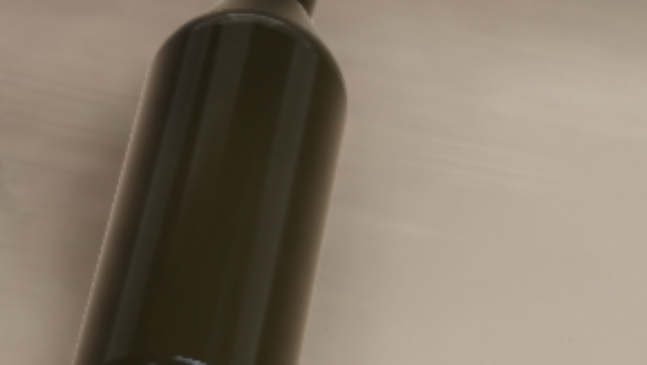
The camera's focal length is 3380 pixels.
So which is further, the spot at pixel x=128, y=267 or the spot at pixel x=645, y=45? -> spot at pixel x=645, y=45
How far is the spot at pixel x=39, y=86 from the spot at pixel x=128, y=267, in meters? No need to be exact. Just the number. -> 0.15
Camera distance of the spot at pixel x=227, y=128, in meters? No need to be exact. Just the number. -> 0.97
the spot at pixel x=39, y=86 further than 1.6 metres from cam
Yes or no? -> No.
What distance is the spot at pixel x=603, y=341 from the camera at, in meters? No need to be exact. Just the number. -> 0.99
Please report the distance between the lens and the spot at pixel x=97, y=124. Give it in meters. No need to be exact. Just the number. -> 1.06
